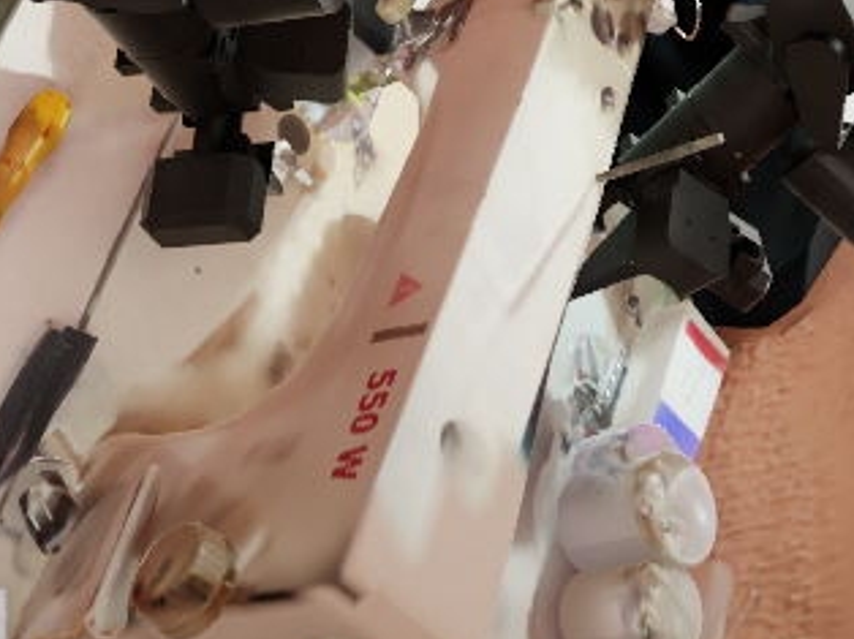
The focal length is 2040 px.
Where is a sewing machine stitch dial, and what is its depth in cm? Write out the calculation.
Location: (159, 594)
Endpoints: (139, 614), (217, 535)
Size in pixels = sqrt((217 - 139)^2 + (614 - 535)^2) = 111 px
True size ≈ 4.7 cm
Distance = focal length * true size / size in pixels = 2040 * 4.7 / 111 = 86.4 cm
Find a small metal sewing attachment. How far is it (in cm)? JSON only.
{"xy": [55, 501], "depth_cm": 100.0}
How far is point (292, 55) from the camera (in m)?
1.041
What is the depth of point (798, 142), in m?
1.185
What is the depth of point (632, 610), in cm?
120.5
